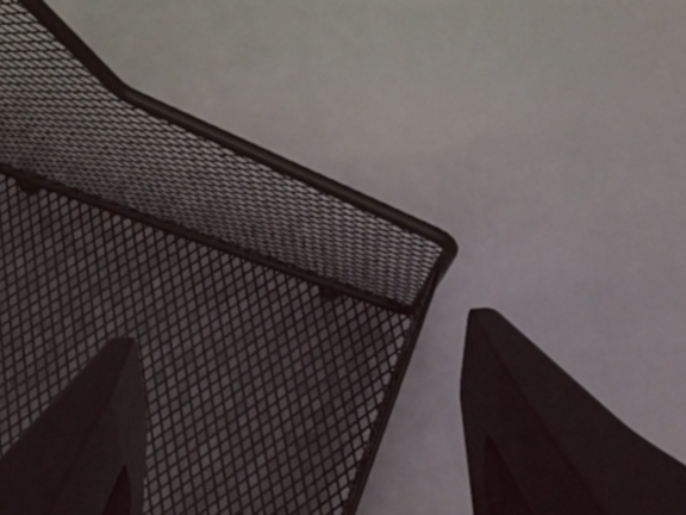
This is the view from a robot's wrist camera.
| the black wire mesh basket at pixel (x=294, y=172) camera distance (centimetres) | 24.6 |
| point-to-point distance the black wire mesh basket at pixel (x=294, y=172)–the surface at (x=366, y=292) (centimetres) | 7.7 |
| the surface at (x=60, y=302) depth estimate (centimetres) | 31.4 |
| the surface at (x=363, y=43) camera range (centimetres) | 36.3 |
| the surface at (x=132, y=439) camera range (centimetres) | 11.2 |
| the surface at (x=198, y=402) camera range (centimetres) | 31.6 |
